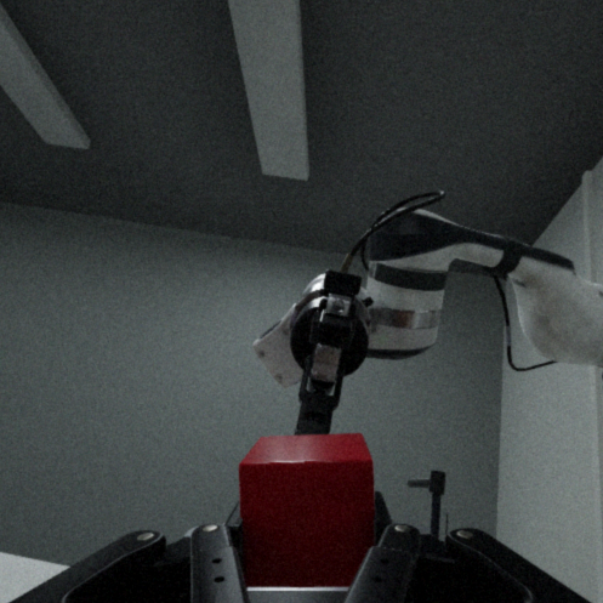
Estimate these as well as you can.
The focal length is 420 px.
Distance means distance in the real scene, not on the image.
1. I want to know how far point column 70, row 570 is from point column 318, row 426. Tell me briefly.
Straight line: 9.0 in.
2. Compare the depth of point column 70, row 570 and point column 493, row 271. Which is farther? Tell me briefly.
Looks like point column 493, row 271.
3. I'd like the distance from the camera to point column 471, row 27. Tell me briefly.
That's 64.4 in.
